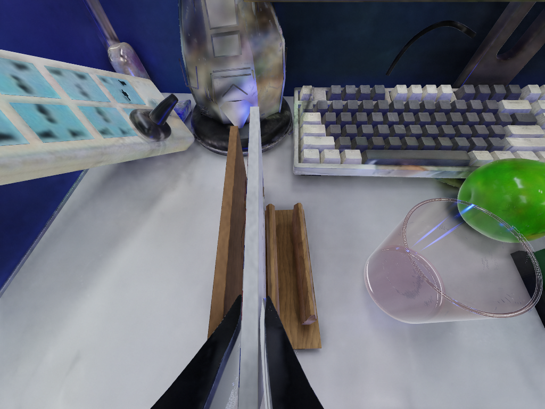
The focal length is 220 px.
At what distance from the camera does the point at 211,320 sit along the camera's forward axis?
9.7 centimetres

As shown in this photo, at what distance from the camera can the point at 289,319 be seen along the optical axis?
18.5 cm

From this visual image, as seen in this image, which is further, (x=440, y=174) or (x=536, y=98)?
(x=536, y=98)

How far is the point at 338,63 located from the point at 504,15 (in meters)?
0.18

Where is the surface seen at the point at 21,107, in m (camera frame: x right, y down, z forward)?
(-0.174, -0.067, 0.152)

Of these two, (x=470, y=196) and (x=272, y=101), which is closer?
(x=470, y=196)

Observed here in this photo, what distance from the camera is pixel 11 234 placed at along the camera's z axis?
0.22 meters

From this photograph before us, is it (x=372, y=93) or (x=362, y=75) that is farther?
(x=362, y=75)

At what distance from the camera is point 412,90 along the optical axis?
287 mm

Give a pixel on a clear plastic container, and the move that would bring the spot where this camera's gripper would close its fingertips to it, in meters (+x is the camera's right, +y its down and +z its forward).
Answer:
(455, 246), offset (0.163, -0.010, 0.087)

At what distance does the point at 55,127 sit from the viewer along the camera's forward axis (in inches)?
6.39

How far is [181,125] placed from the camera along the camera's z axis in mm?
283

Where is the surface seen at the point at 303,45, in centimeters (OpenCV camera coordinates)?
(4.4, -23.1, 31.7)

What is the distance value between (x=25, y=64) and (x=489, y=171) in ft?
1.32

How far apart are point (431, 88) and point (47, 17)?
18.22 inches

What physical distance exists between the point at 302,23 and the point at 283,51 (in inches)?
3.52

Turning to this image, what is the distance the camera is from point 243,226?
18.0cm

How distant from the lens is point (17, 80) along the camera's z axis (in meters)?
0.16
